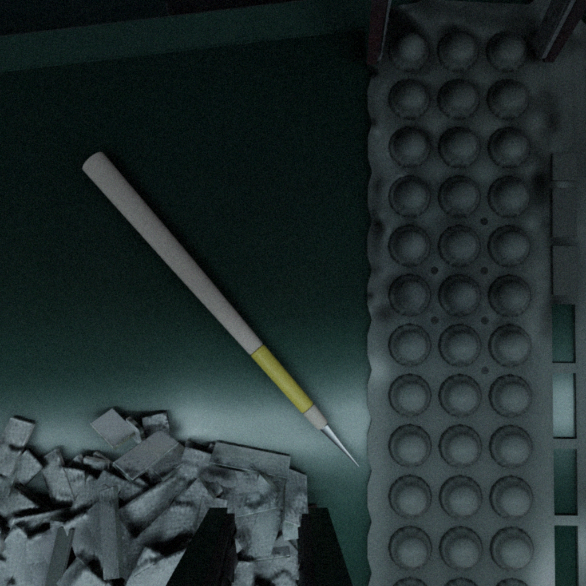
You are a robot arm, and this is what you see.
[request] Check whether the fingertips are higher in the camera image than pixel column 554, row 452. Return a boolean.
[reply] false
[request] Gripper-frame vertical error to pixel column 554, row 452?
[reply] down 11 mm
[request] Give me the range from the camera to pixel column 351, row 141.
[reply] 200 mm
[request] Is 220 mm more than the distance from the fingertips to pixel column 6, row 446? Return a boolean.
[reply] true
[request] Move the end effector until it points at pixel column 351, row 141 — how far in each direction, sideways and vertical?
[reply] right 34 mm, up 137 mm
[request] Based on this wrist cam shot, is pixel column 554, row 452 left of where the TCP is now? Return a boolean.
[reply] false
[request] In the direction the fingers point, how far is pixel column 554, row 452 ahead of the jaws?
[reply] 93 mm
